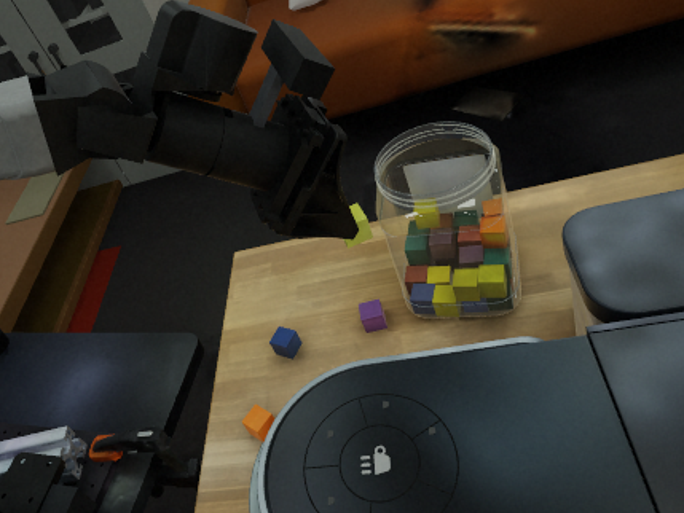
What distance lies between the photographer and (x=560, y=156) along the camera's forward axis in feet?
6.476

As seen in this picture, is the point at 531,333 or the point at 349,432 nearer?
the point at 349,432

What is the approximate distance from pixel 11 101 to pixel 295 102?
0.732ft

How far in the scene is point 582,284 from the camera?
35.1cm

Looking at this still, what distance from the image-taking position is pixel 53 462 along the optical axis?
66.1 centimetres

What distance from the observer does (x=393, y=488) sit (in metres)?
0.300

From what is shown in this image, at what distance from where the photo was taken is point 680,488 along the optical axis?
274mm

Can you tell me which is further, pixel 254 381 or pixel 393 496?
pixel 254 381

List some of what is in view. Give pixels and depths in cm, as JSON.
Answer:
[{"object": "clear jar", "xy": [445, 271], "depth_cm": 68.3}]

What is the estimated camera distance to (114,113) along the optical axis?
39.9 cm

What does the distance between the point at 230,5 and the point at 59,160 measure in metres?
2.053

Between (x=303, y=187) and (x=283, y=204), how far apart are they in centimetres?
2.2

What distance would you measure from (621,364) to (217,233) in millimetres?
1962

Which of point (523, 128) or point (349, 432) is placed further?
point (523, 128)

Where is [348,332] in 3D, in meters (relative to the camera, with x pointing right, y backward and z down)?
(0.003, -0.768, 0.089)

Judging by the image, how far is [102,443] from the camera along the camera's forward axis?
69.7 centimetres

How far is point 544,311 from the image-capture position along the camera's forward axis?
2.359 feet

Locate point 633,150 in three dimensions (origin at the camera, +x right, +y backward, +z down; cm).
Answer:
(80.8, -191.0, -30.8)
